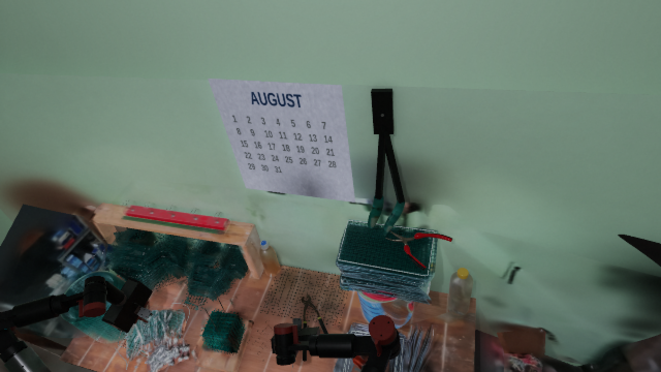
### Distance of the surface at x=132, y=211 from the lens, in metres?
Around 1.59 metres.

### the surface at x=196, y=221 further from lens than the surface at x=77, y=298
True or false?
True.

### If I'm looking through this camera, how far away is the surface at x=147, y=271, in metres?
Around 1.58 metres.

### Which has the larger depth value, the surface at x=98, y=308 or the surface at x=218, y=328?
The surface at x=218, y=328.

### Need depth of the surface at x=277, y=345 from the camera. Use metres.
Around 1.09 metres.

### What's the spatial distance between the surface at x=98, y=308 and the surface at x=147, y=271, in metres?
Around 0.51 metres.

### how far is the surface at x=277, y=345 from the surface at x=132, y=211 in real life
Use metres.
Around 0.86 metres.

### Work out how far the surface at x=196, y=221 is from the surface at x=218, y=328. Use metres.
Around 0.39 metres.

